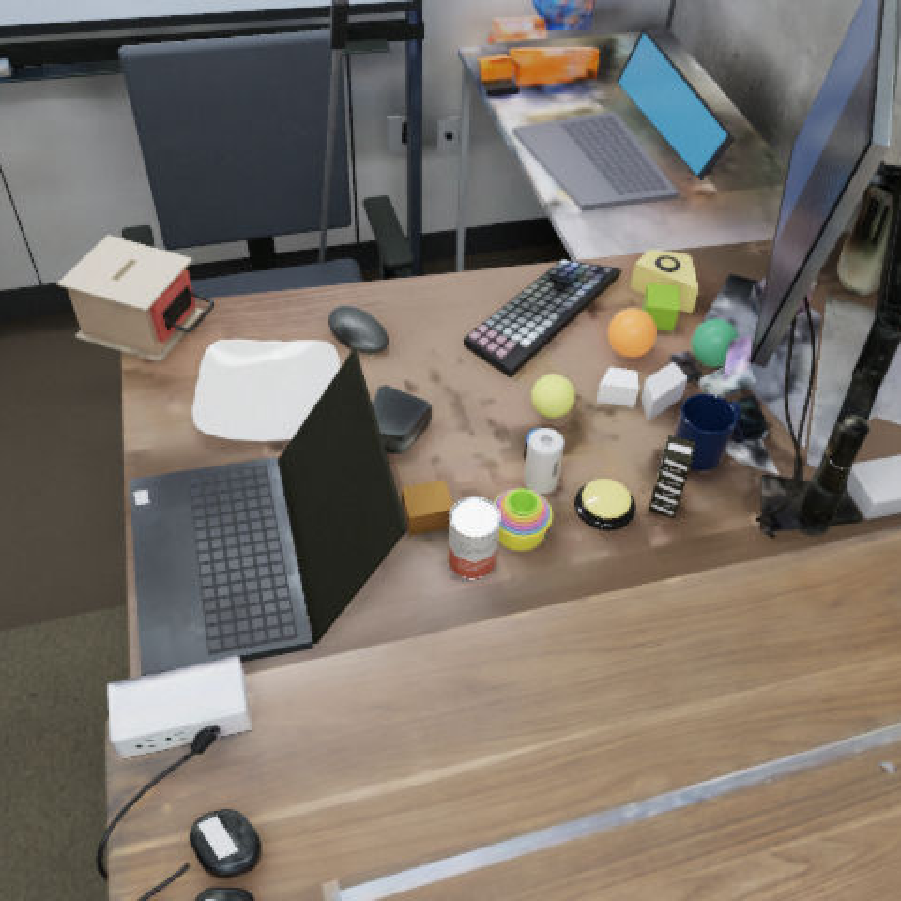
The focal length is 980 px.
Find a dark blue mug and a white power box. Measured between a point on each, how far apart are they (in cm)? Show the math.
Dark blue mug: at (712, 427), depth: about 146.7 cm
White power box: at (136, 731), depth: about 103.0 cm
Offset across the image: about 77.7 cm
Depth offset = 146.7 - 103.0 = 43.7 cm
Total distance = sqrt(offset across the image^2 + depth offset^2) = sqrt(77.7^2 + 43.7^2) = 89.1 cm
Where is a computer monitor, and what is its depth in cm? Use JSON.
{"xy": [821, 192], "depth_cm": 135.3}
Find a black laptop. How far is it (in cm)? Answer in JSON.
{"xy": [203, 571], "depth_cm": 126.2}
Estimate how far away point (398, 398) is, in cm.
145.5
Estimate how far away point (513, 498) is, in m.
1.322
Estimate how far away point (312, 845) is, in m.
1.009
